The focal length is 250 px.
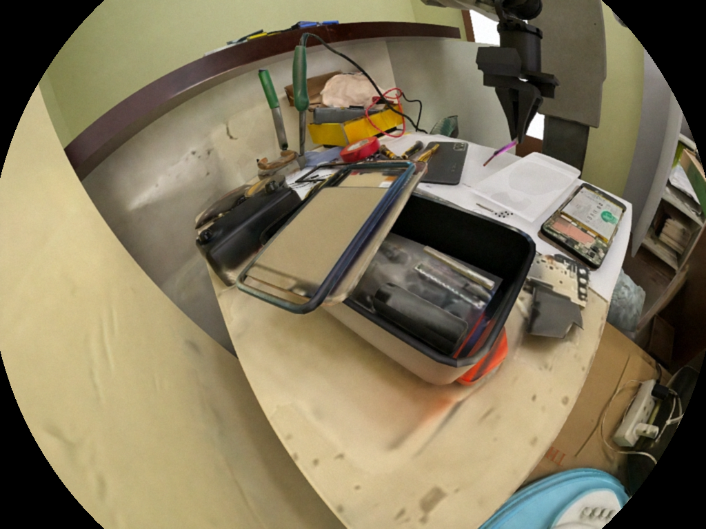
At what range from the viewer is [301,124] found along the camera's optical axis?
0.401 meters

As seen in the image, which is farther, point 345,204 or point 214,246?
point 214,246

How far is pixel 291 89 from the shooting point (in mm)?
489

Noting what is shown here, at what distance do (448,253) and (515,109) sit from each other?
0.261m

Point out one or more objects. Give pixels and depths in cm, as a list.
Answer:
- opened smartphone (559, 231): 18.6 cm
- green soldering iron (298, 82): 34.0 cm
- translucent plastic sheet (540, 188): 23.1 cm
- phone screen (323, 254): 15.1 cm

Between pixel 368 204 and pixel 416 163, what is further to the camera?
pixel 416 163

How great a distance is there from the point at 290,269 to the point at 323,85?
0.597 metres

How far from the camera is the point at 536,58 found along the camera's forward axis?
16.9cm

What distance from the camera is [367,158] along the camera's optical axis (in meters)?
0.389

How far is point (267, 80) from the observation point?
359 millimetres

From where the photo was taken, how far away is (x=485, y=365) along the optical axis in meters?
0.129

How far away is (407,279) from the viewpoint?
178 millimetres

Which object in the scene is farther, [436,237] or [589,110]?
[589,110]

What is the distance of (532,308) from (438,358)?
106 mm

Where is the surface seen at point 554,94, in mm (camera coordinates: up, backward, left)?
(221, -194, -261)

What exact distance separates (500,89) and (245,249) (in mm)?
361

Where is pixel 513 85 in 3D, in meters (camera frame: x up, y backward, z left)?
(0.218, -0.205, -0.195)

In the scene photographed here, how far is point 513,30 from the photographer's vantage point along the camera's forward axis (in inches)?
6.26
